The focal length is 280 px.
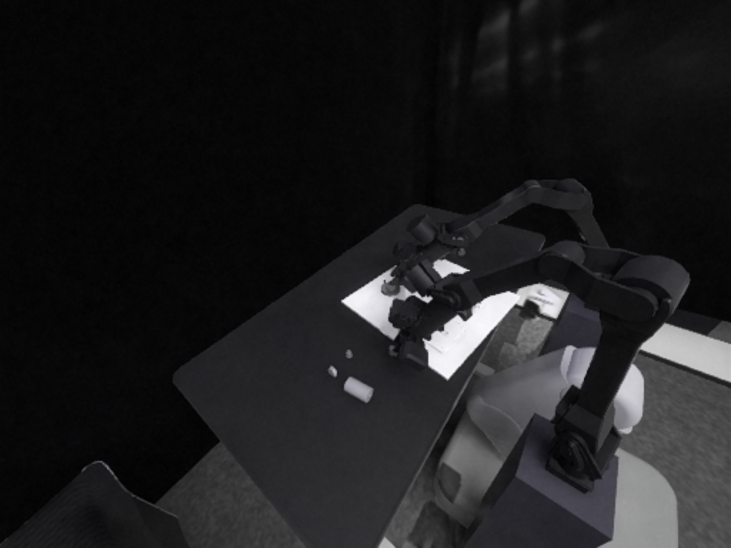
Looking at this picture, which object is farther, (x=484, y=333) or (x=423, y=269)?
(x=484, y=333)

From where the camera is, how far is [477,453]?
3.389ft

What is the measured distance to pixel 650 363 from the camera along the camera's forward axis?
5.014ft

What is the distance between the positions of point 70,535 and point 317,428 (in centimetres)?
42.4

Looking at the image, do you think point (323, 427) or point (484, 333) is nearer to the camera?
point (323, 427)

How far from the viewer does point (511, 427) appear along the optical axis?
2.835ft

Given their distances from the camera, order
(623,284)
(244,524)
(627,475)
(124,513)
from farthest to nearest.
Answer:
(244,524)
(627,475)
(124,513)
(623,284)

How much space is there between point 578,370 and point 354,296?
599 mm

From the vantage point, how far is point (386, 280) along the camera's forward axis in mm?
950

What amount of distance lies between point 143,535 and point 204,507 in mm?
688

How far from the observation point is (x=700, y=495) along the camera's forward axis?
108.0cm

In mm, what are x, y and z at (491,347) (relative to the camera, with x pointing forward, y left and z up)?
(1666, -738, -430)

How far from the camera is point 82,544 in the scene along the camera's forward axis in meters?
0.463

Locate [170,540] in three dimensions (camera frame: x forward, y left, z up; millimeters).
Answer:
(725, 496, -677)

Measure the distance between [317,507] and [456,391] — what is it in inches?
13.69

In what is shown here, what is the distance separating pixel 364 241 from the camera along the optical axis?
3.832 feet

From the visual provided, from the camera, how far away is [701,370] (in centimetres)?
147.5

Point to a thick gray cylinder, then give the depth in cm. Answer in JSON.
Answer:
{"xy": [363, 394], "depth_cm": 61.1}
